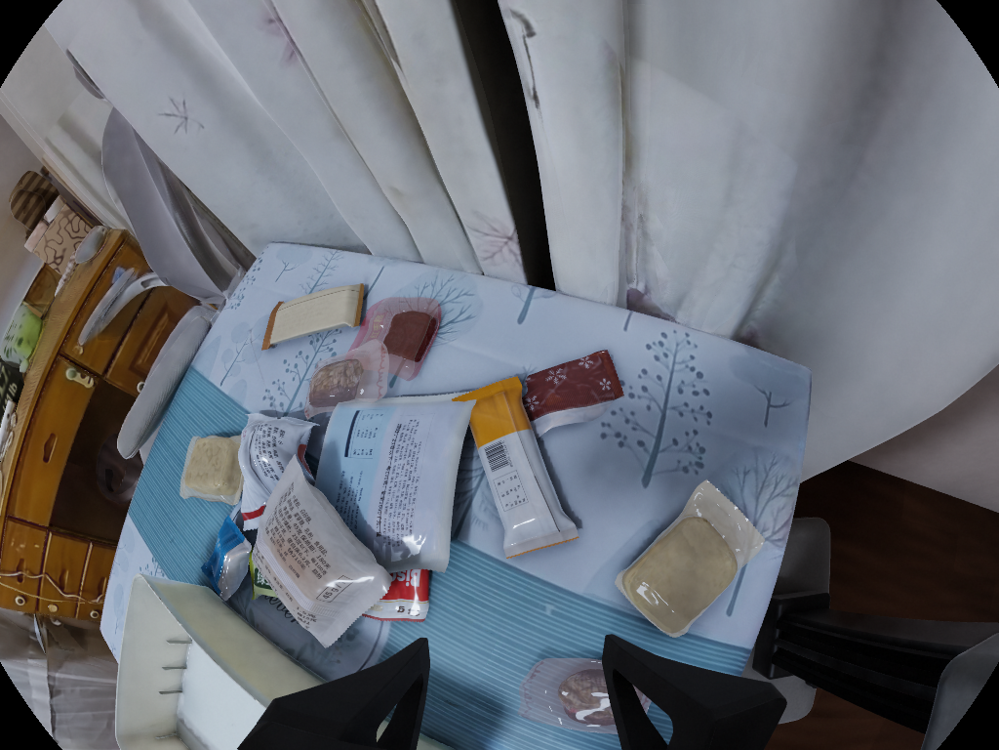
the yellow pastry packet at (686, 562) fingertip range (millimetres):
150
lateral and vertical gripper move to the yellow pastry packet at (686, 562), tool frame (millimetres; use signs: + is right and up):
114, -19
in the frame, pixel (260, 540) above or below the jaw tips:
above
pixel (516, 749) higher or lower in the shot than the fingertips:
lower
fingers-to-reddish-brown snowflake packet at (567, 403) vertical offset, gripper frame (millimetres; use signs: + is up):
81
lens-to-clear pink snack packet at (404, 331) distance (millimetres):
348
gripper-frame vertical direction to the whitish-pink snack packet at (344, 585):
down
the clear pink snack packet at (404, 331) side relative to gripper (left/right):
left
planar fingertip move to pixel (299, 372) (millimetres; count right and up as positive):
-216, 106
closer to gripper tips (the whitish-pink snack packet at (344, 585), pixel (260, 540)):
whitish-pink snack packet at (344, 585)
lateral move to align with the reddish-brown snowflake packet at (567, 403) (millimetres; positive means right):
46
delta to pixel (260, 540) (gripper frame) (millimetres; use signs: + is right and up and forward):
-188, -23, 127
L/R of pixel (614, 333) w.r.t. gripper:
right
